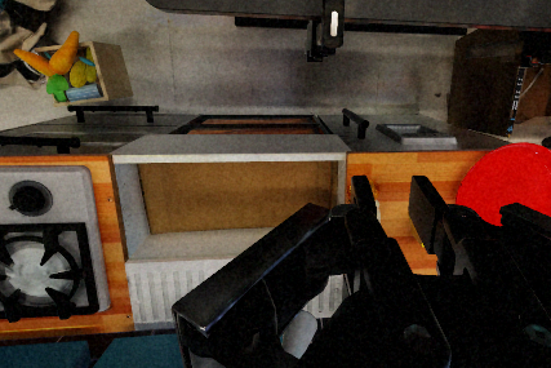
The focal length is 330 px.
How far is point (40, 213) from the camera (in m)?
0.431
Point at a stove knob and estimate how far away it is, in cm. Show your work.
Position in the image: (26, 202)
Edge pixels: (25, 213), (28, 185)
Size in pixels = sqrt((28 - 25)^2 + (213 - 185)^2) = 28 px
Actual size ≈ 3.4 cm
Depth = focal length * actual size / size in pixels = 330 * 3.4 / 28 = 40.1 cm
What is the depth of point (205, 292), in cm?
8.0
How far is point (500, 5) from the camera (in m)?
0.312
